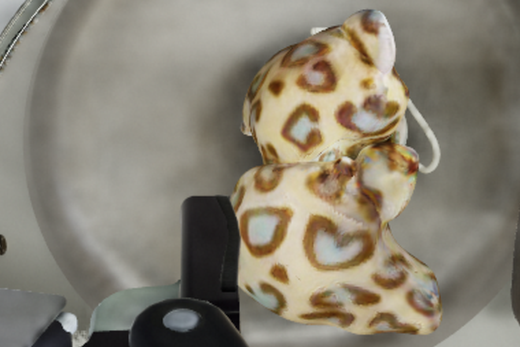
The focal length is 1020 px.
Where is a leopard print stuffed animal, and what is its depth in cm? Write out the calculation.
Position in the image: (344, 73)
Edge pixels: (333, 26), (336, 327)
Size in the image = √((336 - 333)² + (327 - 26)²) = 301 px
True size ≈ 5.9 cm
Distance = focal length × true size / size in the image = 1020 × 5.9 / 301 = 20.0 cm
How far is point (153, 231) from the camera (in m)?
0.242
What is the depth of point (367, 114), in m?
0.196
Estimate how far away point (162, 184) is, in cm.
23.8
